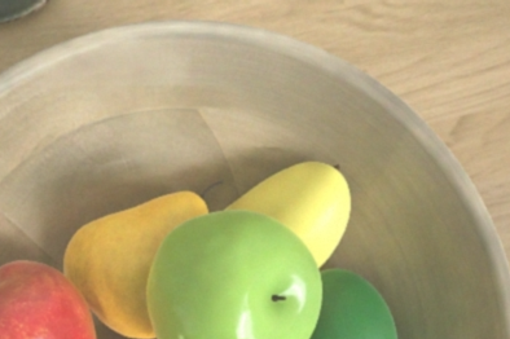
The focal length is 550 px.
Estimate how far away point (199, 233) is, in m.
0.231
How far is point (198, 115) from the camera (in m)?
0.313
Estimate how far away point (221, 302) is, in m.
0.215
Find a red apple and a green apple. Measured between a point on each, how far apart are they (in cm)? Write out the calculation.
Red apple: at (3, 331), depth ≈ 23.3 cm
Green apple: at (212, 328), depth ≈ 21.6 cm
Difference across the image ≈ 8.8 cm
Depth difference = 23.3 - 21.6 = 1.7 cm
Distance = √(difference across the image² + depth difference²) = √(8.8² + 1.7²) = 9.0 cm
